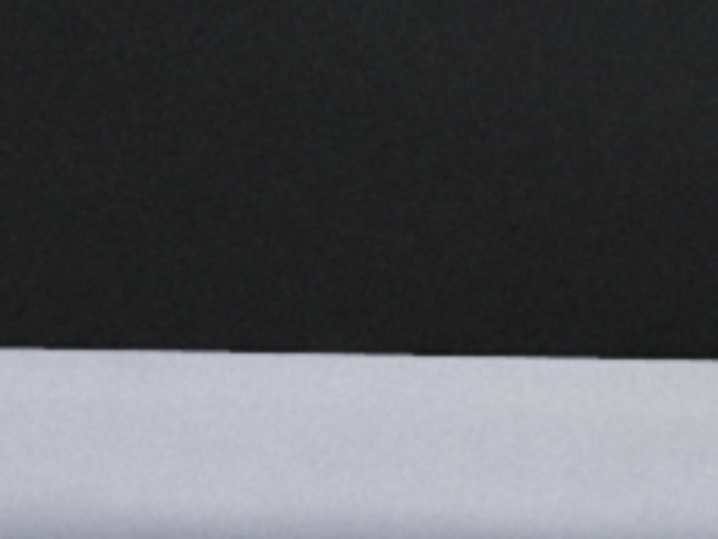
1. I'd like the distance from the camera to the point at x=565, y=345.
(A) 0.23 meters (B) 0.73 meters (C) 1.30 meters (D) 0.41 meters
A
2. Range to the point at x=621, y=423?
(A) 0.33 meters (B) 0.23 meters
B
3. What distance separates the point at x=48, y=244 from the camera?
(A) 0.84 meters (B) 0.43 meters (C) 0.22 meters
C
4. So how far away from us is the point at x=127, y=307 in this picture?
(A) 0.22 meters (B) 0.11 meters
A
5. What is the distance between the camera and the point at x=74, y=502?
(A) 0.22 meters (B) 0.41 meters (C) 1.41 meters (D) 0.76 meters
A
6. What is the distance between the camera and the point at x=533, y=130?
(A) 0.23 meters (B) 0.11 meters
A
7. Calculate the distance from the point at x=74, y=502 to the point at x=48, y=244.
(A) 0.06 meters (B) 0.03 meters
B
